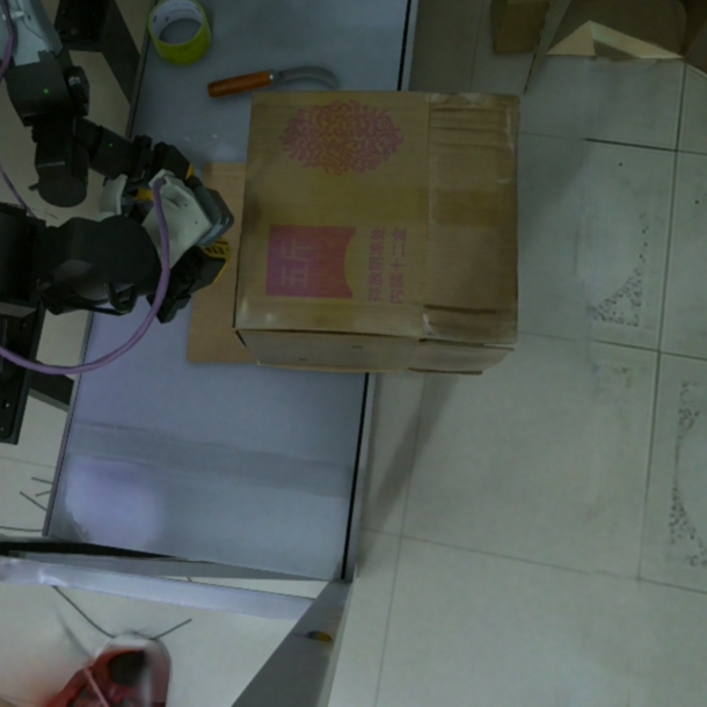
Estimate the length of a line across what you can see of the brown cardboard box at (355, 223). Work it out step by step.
Real size ≈ 34.0 cm
Opposite edges: (352, 371), (359, 90)
Size in pixels = √((359 - 352)² + (371 - 90)²) = 281 px
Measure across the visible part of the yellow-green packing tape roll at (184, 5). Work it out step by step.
Real size ≈ 8.3 cm
Opposite edges: (153, 39), (207, 21)
Size in pixels = √((207 - 153)² + (39 - 21)²) = 57 px
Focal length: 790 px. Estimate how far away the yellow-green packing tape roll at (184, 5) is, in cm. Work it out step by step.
Depth = focal length · real size / size in pixels = 790 · 8.3 / 57 = 115.0 cm
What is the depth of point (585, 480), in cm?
173.0
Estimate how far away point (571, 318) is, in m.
1.82
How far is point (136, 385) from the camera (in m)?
1.07
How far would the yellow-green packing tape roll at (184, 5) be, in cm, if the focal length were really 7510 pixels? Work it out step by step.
Depth = focal length · real size / size in pixels = 7510 · 8.3 / 57 = 1093.6 cm
